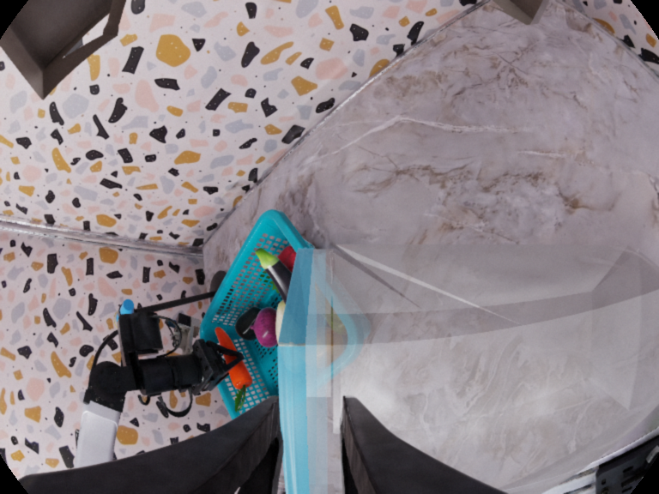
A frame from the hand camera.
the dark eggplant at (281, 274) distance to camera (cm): 39.2
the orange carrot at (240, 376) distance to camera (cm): 42.1
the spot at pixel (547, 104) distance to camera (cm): 24.3
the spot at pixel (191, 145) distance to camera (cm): 49.2
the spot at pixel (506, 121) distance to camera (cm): 28.5
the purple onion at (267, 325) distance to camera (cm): 44.1
